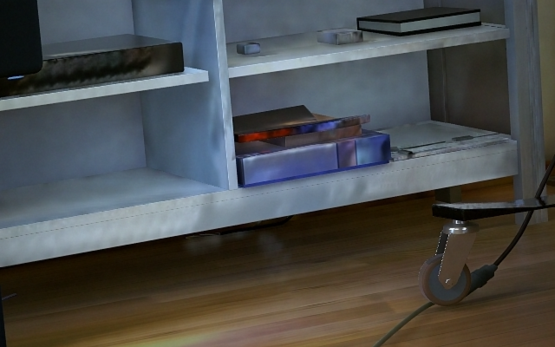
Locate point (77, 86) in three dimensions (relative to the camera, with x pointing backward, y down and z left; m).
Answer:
(-3.106, -0.131, 0.300)

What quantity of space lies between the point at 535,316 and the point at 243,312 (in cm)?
43.6

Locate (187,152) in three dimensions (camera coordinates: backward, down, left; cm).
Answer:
(-332.7, -3.4, 14.5)

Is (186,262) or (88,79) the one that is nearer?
(88,79)

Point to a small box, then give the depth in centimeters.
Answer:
(329, 35), 338.9 centimeters

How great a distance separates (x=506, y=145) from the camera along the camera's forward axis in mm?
3455

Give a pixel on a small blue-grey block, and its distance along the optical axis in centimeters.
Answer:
(250, 48), 333.6 centimeters

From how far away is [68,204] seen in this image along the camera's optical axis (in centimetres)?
320.0

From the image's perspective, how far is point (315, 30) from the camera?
3598 mm

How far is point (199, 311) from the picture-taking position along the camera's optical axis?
10.020 feet

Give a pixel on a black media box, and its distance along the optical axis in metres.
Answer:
(146, 52), 3.150 metres

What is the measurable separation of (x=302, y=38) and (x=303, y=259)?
1.310 ft

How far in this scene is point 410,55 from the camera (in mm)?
3697

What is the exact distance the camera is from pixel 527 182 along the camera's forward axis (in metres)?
3.472

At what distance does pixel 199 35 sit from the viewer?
322.3 cm

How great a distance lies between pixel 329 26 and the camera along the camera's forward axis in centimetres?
361.1

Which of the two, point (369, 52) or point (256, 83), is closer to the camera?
point (369, 52)

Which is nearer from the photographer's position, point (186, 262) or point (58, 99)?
point (58, 99)

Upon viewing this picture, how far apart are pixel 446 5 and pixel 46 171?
0.780 m

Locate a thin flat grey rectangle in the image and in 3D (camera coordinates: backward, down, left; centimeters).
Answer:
(427, 141), at (-347.8, -5.3, -25.2)

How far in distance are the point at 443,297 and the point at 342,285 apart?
26.1 centimetres

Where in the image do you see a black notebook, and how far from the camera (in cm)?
(440,17), 345.5 cm
